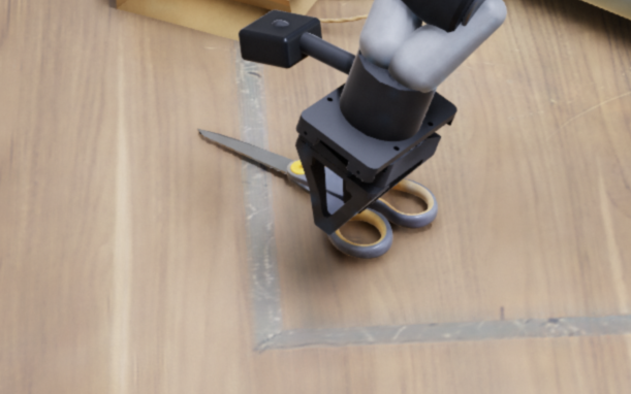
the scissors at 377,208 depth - 5.9 feet
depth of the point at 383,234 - 5.8 feet
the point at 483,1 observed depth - 5.3 feet
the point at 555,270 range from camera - 5.8 feet
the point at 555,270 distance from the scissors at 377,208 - 0.4 feet
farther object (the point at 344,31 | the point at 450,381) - The point at 344,31
